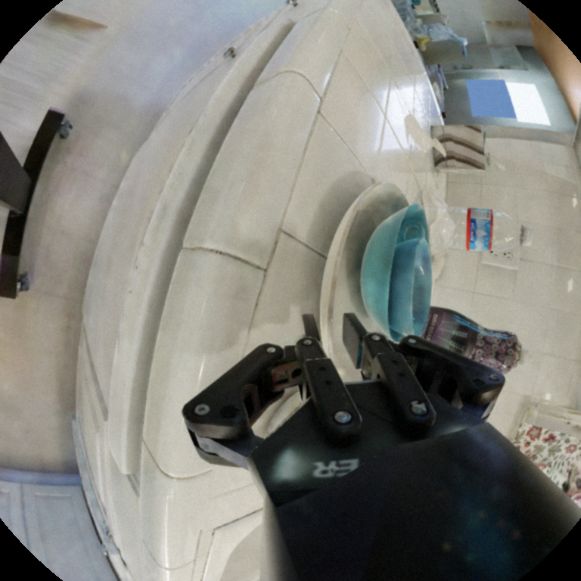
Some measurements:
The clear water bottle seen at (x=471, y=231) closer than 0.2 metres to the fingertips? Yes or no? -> No.
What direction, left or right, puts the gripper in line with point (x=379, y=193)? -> Right!
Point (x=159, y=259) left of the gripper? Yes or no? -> Yes.
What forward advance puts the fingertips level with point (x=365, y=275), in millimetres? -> It's 58 millimetres.
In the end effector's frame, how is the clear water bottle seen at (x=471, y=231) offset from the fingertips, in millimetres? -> Go 233 millimetres right, 69 millimetres up and 132 millimetres forward.
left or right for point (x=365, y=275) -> Point (x=365, y=275)? right.
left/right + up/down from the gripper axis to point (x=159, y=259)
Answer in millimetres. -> The sideways and vertical offset from the gripper's axis to point (x=159, y=259) is 126 millimetres left and 44 millimetres up.
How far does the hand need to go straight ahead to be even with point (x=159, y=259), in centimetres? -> 2.8 centimetres.
